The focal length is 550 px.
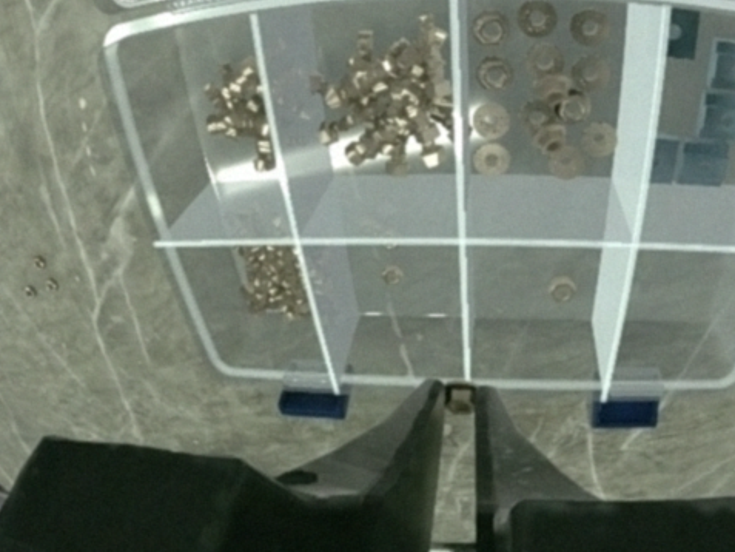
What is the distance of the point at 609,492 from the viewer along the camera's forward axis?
0.908 feet

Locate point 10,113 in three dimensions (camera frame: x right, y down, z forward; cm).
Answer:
(-15.9, -7.0, 20.2)

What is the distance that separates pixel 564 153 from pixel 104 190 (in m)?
0.18

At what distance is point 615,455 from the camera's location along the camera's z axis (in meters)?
0.26

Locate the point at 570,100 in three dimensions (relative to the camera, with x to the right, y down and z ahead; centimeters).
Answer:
(5.8, -5.2, 14.9)

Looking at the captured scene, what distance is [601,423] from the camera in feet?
0.62

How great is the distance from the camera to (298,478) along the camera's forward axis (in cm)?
7.6

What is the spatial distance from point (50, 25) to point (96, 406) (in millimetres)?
235

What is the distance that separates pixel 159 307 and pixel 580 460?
0.23 m

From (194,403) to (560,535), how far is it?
0.29m

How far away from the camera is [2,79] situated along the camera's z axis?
7.57 inches

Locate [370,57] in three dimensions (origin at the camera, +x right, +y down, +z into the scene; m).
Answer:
(-0.001, -0.065, 0.157)

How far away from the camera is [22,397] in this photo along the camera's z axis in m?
0.34

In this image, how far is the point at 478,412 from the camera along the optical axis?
0.11m

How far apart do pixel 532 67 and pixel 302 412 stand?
142 mm

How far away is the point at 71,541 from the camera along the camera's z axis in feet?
0.10

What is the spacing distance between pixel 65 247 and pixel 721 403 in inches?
12.75

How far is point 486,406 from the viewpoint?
119 millimetres
